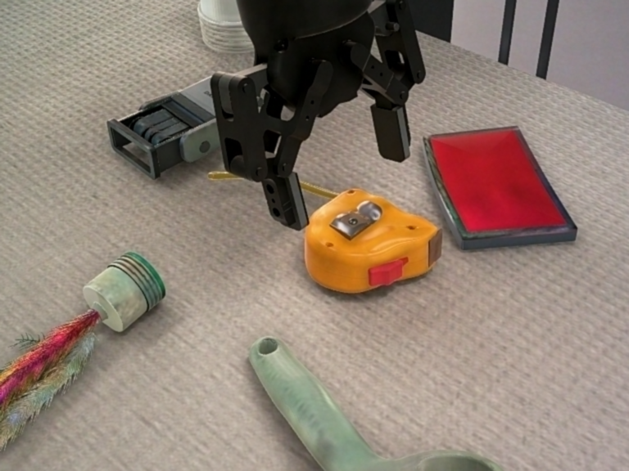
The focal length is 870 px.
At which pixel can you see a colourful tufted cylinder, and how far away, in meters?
(125, 285), 0.519 meters

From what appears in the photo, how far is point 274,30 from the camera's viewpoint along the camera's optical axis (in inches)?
18.04

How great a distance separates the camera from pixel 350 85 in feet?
1.67

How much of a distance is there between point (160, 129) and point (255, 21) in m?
0.22

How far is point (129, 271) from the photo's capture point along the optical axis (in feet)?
1.72

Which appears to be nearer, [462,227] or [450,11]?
[462,227]

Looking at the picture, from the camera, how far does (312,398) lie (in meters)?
0.45

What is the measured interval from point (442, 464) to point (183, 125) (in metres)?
0.35

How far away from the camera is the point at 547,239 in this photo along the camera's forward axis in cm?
58.0

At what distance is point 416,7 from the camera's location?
1053mm

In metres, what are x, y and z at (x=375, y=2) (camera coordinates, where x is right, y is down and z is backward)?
(0.037, -0.140, -0.523)

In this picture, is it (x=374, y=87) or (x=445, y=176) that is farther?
(x=445, y=176)

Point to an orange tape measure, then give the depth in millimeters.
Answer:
(354, 224), 545 millimeters

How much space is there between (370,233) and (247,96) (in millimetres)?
131

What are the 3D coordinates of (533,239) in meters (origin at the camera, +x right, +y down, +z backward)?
(0.146, 0.003, -0.579)

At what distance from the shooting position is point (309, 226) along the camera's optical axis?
0.55 metres

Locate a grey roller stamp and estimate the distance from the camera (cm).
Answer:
(164, 123), 66.6 cm

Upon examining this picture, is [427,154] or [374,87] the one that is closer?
[374,87]

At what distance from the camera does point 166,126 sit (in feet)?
2.17

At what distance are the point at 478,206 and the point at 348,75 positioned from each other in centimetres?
14.8
